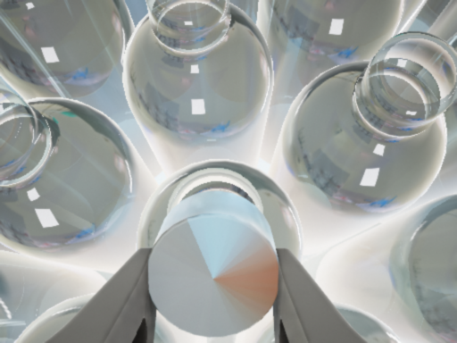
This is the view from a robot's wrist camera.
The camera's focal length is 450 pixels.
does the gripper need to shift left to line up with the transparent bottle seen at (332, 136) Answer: no
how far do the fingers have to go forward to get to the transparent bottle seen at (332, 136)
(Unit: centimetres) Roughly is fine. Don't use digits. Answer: six centimetres
